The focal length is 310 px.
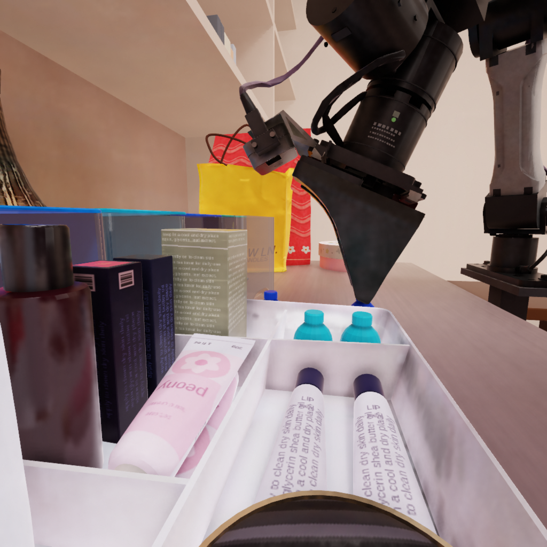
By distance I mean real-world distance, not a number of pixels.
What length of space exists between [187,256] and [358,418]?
13.3 centimetres

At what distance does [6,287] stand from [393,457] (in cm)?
14.9

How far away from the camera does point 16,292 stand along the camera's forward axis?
9.7 cm

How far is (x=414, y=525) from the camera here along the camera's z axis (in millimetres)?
76

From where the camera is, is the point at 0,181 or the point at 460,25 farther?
the point at 0,181

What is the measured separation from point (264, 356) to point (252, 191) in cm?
52.7

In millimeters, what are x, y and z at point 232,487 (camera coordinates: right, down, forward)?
(-16, 82, 118)

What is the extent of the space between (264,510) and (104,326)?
94mm

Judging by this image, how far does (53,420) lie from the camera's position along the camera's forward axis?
0.103m

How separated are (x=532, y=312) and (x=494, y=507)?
104.4cm

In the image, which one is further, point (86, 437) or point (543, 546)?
point (86, 437)

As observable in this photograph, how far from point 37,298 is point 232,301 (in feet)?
0.393

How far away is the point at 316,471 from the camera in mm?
117

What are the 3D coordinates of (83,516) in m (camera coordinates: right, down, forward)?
(-0.056, 0.071, 0.091)

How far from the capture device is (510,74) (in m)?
0.409

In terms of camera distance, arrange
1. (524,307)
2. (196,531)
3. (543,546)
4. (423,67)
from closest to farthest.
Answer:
(543,546) → (196,531) → (423,67) → (524,307)

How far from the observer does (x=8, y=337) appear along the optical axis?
0.312ft

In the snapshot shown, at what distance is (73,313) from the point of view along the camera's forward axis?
104 mm

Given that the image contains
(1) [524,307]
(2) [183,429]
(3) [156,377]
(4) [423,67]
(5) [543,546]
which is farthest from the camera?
(1) [524,307]

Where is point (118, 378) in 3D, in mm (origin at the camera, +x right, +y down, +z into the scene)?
(-68, 46, 136)

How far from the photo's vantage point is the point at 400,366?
0.569ft

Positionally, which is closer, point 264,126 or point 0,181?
point 264,126

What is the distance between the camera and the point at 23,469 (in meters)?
0.069
